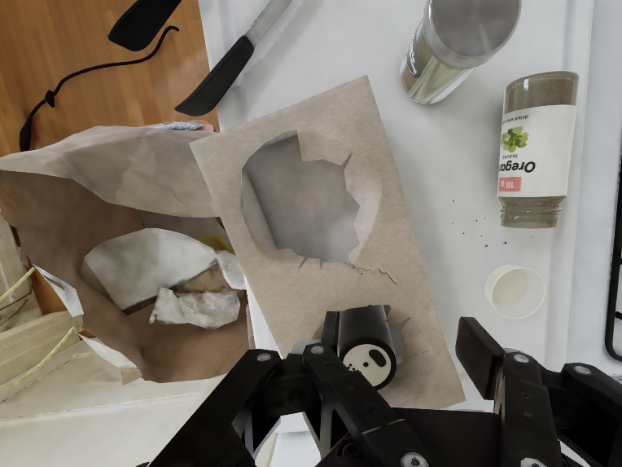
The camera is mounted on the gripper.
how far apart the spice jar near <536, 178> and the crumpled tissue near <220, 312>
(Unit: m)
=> 0.479
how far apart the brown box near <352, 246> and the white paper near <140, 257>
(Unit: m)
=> 0.348
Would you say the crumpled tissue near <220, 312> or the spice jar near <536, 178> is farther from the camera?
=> crumpled tissue
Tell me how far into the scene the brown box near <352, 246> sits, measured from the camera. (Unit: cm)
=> 27.2
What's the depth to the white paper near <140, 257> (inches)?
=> 17.8
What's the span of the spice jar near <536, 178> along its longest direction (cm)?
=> 10.1
